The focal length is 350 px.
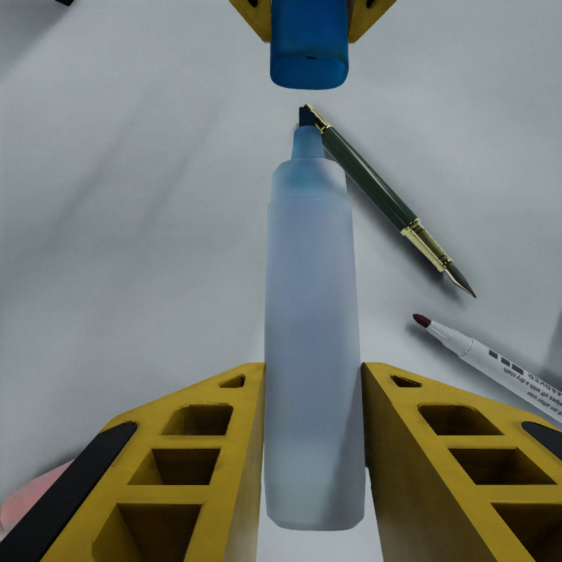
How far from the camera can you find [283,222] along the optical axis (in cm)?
9.7

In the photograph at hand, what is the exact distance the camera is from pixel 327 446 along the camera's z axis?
0.271ft

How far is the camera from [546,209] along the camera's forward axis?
0.197 m

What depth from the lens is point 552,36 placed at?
223mm

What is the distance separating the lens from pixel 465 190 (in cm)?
19.9

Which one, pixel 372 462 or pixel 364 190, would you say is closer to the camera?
pixel 372 462

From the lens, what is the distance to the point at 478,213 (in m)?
0.196

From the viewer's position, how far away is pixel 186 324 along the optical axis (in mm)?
181

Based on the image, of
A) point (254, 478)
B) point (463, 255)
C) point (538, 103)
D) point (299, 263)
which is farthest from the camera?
point (538, 103)

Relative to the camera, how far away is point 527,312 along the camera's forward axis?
18.4cm

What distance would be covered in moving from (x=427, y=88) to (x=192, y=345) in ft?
0.666

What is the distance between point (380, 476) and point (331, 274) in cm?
4.8

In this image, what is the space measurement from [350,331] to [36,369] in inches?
6.56

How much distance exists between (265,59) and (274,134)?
0.172 feet

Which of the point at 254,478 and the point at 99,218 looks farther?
the point at 99,218

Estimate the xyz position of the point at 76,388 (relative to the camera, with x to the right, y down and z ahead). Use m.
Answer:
(-0.101, 0.053, 0.174)

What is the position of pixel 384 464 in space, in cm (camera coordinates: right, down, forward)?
(2.1, 3.8, 7.3)
